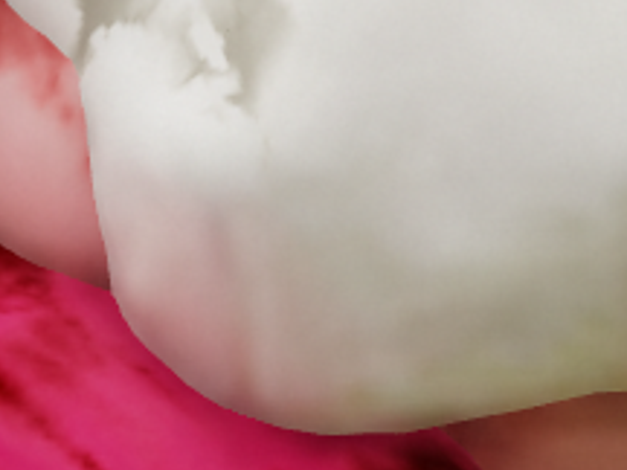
I want to know how far the spot at <129, 216> is from the camera. Use a full sentence. The distance between the camera and the spot at <129, 216> comes out to 429 mm.
Give me the range from the camera to the spot at <410, 230>. Use a full sentence. Along the camera's viewing axis, the spot at <410, 230> is 432 mm out.
Work out how far the spot at <56, 224> is from the camera's viewpoint. Use a full sentence. The distance from the camera to the spot at <56, 224> is 440 mm.
Estimate depth: the spot at <207, 91>. Use a full sentence. In camera coordinates, the spot at <207, 91> has a depth of 424 mm.
